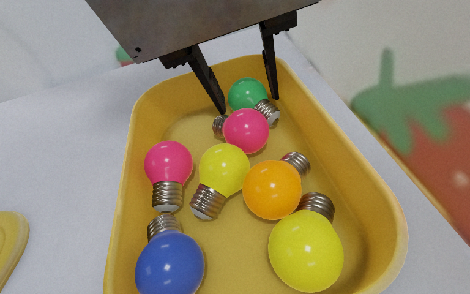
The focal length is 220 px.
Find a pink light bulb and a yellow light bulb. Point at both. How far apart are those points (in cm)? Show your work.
Pink light bulb: at (174, 169), depth ≈ 18.9 cm
Yellow light bulb: at (312, 237), depth ≈ 12.1 cm
Difference across the image ≈ 9.7 cm
Depth difference = 18.9 − 12.1 = 6.8 cm
Distance = √(difference across the image² + depth difference²) = √(9.7² + 6.8²) = 11.8 cm
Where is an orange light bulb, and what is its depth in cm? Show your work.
Pixel: (267, 180)
Opposite edges: (246, 173), (301, 192)
Apparent size = √((301 − 246)² + (192 − 173)²) = 58 px
True size ≈ 4.0 cm
Depth = focal length × true size ÷ apparent size = 220 × 4.0 ÷ 58 = 15.2 cm
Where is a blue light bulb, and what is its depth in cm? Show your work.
Pixel: (174, 271)
Opposite edges: (140, 254), (203, 254)
Apparent size = 203 − 140 = 63 px
True size ≈ 3.9 cm
Depth = focal length × true size ÷ apparent size = 220 × 3.9 ÷ 63 = 13.6 cm
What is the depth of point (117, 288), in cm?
12.4
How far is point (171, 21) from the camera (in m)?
0.156
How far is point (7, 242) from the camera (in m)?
0.208
